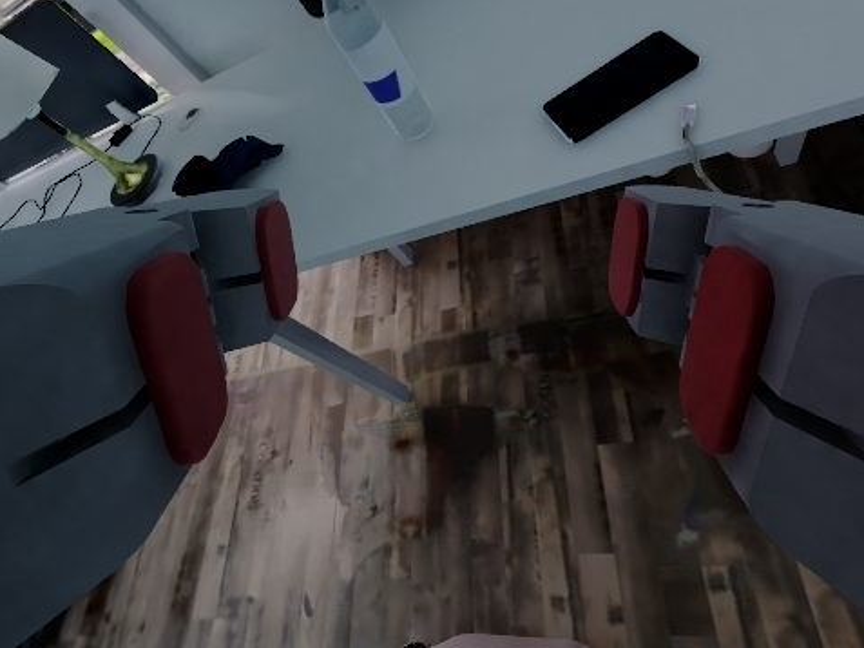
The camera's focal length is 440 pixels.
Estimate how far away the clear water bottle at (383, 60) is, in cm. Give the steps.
Actual size ≈ 6.0 cm
Endpoints: (356, 75), (400, 51)
Apparent size = √((400 − 356)² + (75 − 51)²) = 50 px
Depth = focal length × actual size ÷ apparent size = 440 × 6.0 ÷ 50 = 52.8 cm
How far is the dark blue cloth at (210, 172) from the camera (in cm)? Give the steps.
Actual size ≈ 18.3 cm
Endpoints: (172, 189), (280, 144)
Apparent size = √((280 − 172)² + (189 − 144)²) = 117 px
Depth = focal length × actual size ÷ apparent size = 440 × 18.3 ÷ 117 = 68.8 cm
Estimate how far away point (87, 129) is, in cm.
110.4
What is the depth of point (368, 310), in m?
1.55
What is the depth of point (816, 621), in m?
0.81
